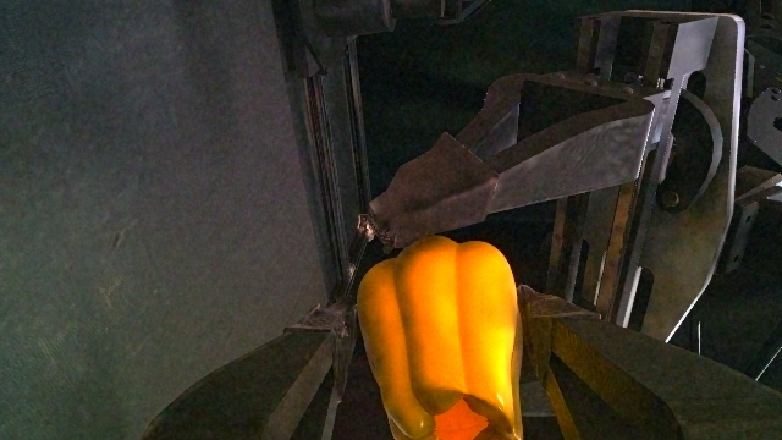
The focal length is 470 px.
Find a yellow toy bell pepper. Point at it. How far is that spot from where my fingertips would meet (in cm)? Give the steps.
Where the fingertips would meet: at (434, 301), depth: about 15.1 cm
Yellow toy bell pepper: at (455, 318), depth: about 11.6 cm
Ahead = object depth - fingertip depth = 11.6 - 15.1 = -3.5 cm
Right of the fingertips: about 0.2 cm
Down from the fingertips: about -0.2 cm
Total distance = sqrt(ahead^2 + right^2 + down^2) = sqrt((-3.5)^2 + 0.2^2 + (-0.2)^2) = 3.5 cm
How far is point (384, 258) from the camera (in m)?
0.791
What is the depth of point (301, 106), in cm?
55.0
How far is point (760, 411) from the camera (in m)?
0.071
